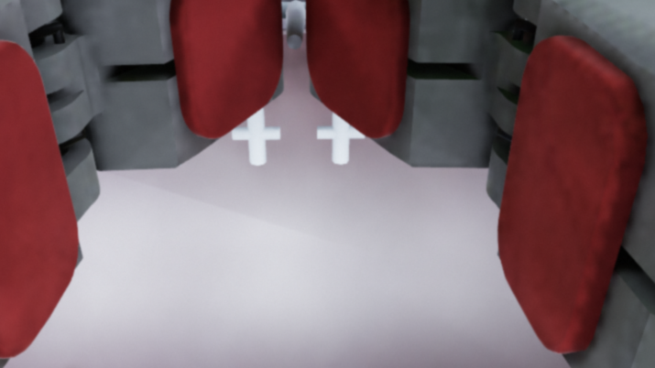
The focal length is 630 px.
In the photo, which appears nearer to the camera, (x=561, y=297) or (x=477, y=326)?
(x=561, y=297)

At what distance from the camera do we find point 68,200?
7.5 centimetres

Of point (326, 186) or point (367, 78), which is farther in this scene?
point (326, 186)

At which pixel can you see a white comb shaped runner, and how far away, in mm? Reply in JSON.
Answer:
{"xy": [257, 151], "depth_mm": 158}

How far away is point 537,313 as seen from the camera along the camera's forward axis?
0.068 metres

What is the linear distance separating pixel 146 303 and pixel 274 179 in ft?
0.209

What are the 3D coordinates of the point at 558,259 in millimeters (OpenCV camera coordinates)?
(23, 7, 63)

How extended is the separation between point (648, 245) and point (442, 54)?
5.1cm

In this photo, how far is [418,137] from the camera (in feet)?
0.337

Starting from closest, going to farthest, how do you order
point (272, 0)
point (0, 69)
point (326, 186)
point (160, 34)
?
point (0, 69)
point (160, 34)
point (272, 0)
point (326, 186)

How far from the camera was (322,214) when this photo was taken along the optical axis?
0.725 ft

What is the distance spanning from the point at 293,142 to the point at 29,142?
0.153 m

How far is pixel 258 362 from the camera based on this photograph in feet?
0.745

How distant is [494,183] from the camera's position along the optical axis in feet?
0.322

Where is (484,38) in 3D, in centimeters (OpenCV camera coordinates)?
(2.3, -2.2, 9.4)

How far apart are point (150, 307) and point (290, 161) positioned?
72 millimetres

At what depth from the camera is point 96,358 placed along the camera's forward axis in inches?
8.84

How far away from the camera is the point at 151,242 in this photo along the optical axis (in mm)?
220
